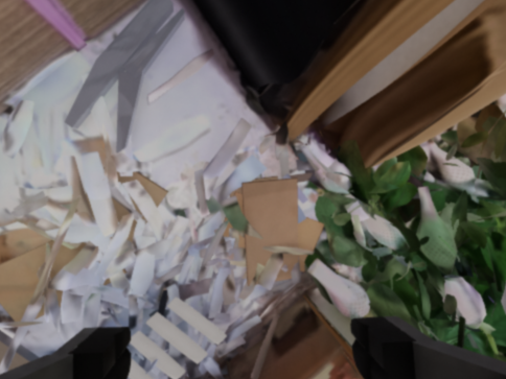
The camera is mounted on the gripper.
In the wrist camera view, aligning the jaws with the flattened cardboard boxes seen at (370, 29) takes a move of 6.4 cm to the right and 13.3 cm up.
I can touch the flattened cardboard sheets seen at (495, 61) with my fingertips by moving 12.3 cm to the right, 11.8 cm up and 2.1 cm forward.
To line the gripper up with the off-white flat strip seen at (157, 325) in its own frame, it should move 8.6 cm to the left and 8.3 cm down.
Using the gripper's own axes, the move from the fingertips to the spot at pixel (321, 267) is 9.6 cm to the right, 2.0 cm down and 17.6 cm forward.
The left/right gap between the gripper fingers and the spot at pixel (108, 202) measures 13.5 cm to the left.
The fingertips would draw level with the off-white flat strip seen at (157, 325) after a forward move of 17.6 cm.
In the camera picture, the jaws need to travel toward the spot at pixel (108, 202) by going up.
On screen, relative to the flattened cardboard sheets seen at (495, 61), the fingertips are lower.
